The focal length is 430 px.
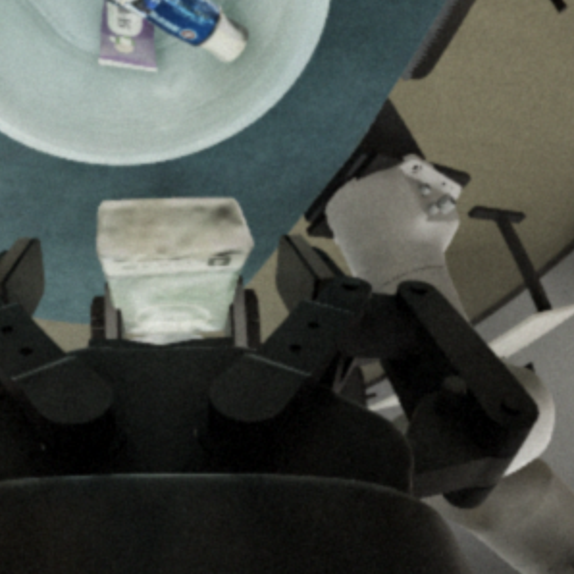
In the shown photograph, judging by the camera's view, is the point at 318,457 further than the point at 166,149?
No

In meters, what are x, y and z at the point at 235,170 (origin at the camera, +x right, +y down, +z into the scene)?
(-0.057, -0.133, 0.478)

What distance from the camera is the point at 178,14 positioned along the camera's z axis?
22.9 cm

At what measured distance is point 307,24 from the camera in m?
0.234

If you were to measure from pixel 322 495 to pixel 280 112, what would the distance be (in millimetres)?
428

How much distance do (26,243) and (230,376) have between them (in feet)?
0.307

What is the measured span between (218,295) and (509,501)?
442 mm

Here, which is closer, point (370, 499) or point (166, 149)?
point (370, 499)

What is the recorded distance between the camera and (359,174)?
20.84 inches

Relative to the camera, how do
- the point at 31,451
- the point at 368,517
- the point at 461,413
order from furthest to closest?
the point at 461,413
the point at 31,451
the point at 368,517

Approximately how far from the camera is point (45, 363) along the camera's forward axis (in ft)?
0.219

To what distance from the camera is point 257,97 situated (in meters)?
0.280

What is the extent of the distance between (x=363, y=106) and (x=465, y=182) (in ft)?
0.841

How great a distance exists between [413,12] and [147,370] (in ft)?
1.323

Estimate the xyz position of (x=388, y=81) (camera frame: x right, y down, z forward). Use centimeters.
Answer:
(11.6, -20.4, 41.3)

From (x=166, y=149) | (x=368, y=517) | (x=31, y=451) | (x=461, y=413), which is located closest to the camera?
(x=368, y=517)

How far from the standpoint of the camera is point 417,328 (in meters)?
0.105

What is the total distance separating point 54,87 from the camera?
270 mm

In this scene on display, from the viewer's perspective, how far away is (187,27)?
0.240 m

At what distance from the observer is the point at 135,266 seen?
0.478 feet

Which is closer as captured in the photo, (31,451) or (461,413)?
(31,451)

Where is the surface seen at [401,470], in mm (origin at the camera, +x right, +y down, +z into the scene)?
(20, 30, 66)

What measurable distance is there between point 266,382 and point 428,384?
0.154ft
